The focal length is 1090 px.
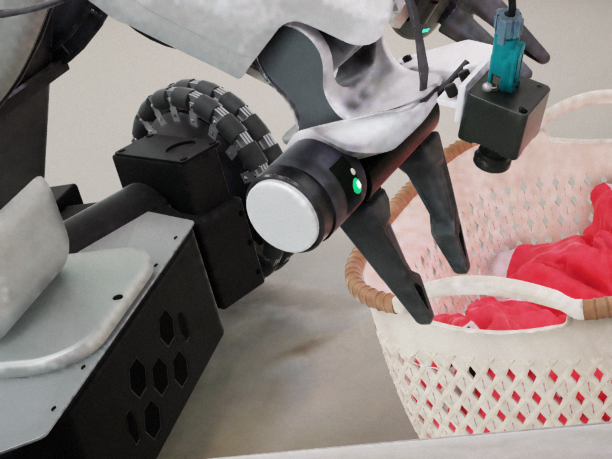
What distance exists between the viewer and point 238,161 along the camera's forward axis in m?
0.98

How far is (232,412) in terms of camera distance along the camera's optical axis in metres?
0.88

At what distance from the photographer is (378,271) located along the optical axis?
0.55m

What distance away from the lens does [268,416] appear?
0.86m

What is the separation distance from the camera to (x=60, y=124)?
6.011 ft

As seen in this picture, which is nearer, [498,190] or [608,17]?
[498,190]

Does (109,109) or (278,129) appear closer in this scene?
(278,129)

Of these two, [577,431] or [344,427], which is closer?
[577,431]

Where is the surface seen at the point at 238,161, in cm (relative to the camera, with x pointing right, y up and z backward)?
(-6.1, 6.1, -97.7)

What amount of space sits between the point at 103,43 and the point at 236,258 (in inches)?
59.47

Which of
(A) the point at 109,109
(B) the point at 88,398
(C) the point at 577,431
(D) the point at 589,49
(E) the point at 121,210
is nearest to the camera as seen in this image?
(C) the point at 577,431

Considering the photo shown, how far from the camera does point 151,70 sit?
6.644 feet

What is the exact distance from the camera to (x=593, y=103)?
33.04 inches

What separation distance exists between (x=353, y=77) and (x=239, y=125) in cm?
44.0

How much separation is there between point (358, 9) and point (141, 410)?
15.11 inches

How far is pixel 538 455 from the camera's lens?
18.0cm

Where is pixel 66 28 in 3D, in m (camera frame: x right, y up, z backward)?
(-0.169, 0.142, -0.770)

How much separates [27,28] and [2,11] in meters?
0.18

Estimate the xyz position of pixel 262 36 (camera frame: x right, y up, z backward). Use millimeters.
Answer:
(-20, 86, -489)

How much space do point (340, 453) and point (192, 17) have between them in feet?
1.02

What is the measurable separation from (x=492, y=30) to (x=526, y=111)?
127.2 cm

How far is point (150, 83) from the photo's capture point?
6.364 feet

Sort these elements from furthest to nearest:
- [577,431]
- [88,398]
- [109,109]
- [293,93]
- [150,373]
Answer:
[109,109], [150,373], [88,398], [293,93], [577,431]
